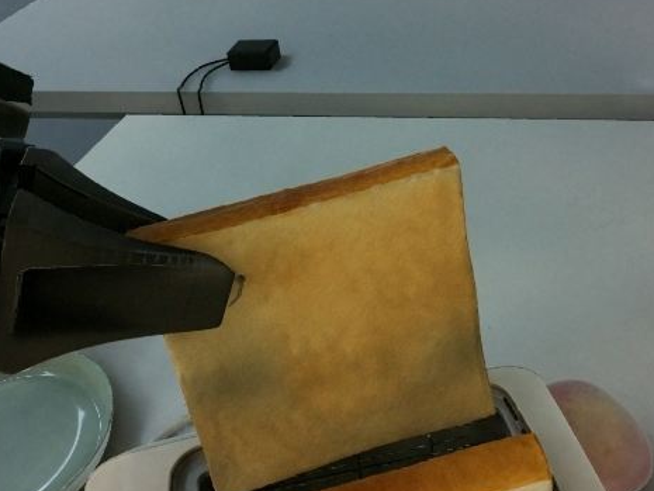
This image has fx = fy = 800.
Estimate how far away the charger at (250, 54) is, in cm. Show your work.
Physical size ≈ 7.2 cm
Edge pixels: (226, 54), (280, 54)
Apparent size = 280 - 226 = 54 px
Distance from the camera = focal length · physical size / apparent size = 800 · 7.2 / 54 = 106.7 cm
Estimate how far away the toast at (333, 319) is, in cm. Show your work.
Physical size ≈ 10.9 cm
Edge pixels: (174, 365), (474, 279)
Apparent size = √((474 - 174)² + (365 - 279)²) = 312 px
Distance from the camera = focal length · physical size / apparent size = 800 · 10.9 / 312 = 27.9 cm
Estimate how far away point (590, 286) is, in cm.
65.4
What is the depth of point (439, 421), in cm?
31.3
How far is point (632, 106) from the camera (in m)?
0.887
